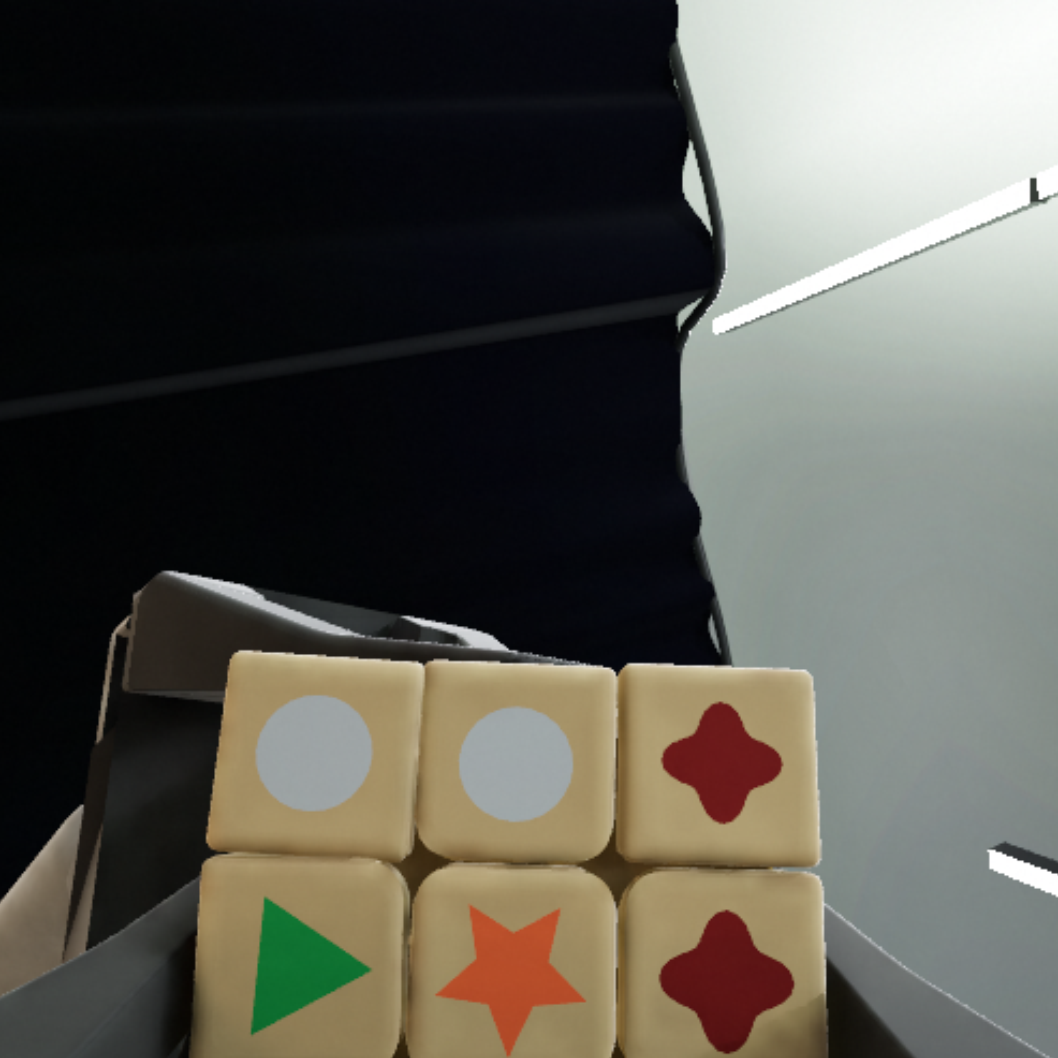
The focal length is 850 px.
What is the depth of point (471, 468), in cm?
170.9
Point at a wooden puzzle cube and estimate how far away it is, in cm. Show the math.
Location: (400, 1046)
Edges: (193, 987), (825, 1007)
Apparent span = √((825 - 193)² + (1007 - 987)²) = 632 px
Actual span ≈ 5.6 cm
Distance = focal length · actual span / apparent span = 850 · 5.6 / 632 = 7.5 cm
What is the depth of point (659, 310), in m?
1.691
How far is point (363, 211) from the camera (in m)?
1.427
